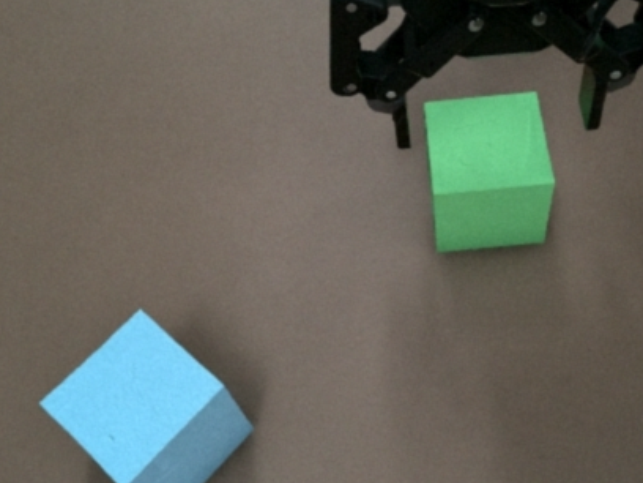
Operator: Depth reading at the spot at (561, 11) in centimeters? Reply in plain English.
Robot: Estimated at 32.0 cm.
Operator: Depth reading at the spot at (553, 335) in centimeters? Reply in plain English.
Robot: Estimated at 41.9 cm.
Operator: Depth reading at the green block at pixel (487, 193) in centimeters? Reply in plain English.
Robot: Estimated at 40.3 cm.
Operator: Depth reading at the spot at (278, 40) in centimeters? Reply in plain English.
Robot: Estimated at 55.6 cm.
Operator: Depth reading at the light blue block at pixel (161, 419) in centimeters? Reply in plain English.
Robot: Estimated at 36.4 cm.
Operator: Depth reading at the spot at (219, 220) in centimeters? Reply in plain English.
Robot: Estimated at 48.7 cm.
